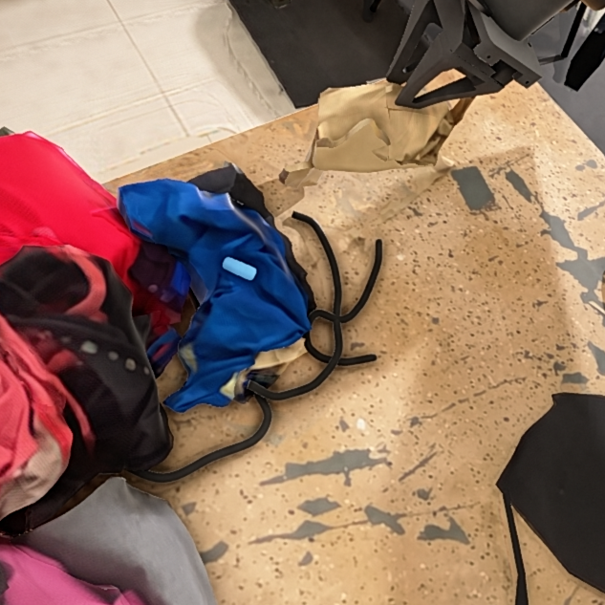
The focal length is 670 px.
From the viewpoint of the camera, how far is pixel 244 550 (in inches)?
18.27

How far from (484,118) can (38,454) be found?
52.3 cm

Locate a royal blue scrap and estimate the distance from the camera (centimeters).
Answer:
[229,341], 50.8 centimeters

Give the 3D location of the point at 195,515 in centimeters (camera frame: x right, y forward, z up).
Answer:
(-7.4, 46.9, -14.7)

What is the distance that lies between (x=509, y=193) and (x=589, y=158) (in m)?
0.11

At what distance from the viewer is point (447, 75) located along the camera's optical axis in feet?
2.29

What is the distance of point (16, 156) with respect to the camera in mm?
492

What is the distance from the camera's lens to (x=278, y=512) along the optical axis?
47.8cm

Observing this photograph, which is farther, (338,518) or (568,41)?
(568,41)

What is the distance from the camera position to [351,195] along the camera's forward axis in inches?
24.04

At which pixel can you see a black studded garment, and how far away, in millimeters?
(55, 302), 416 millimeters

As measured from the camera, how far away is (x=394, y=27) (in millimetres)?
1860

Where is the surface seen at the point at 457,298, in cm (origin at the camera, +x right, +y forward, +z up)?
(13.4, 57.9, 0.3)

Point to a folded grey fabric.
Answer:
(149, 543)

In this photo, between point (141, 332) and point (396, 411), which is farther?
point (396, 411)

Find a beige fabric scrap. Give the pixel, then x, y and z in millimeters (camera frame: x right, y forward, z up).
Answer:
[343,131], at (32, 523, 134)

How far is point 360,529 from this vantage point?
48.2 centimetres

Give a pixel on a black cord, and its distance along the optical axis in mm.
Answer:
(189, 468), 475 mm

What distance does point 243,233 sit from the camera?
51.4cm

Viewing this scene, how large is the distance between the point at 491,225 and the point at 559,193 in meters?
0.09

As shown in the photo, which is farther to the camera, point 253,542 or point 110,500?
point 253,542

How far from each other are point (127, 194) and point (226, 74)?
1312 mm
